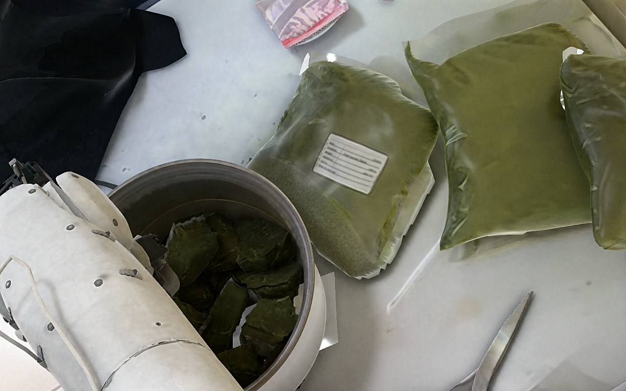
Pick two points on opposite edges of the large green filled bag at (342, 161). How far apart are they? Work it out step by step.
Real size ≈ 16.8 cm
Edges: (277, 126), (422, 204)
Apparent size = √((422 − 277)² + (204 − 126)²) = 165 px
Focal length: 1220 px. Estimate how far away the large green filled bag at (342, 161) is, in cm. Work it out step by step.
Distance = focal length × real size / apparent size = 1220 × 16.8 / 165 = 124.2 cm
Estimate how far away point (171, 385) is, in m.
0.660
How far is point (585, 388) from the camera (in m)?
1.084
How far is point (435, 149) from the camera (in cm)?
120.5
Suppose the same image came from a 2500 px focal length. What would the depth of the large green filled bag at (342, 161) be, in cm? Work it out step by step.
Distance = focal length × real size / apparent size = 2500 × 16.8 / 165 = 254.5 cm
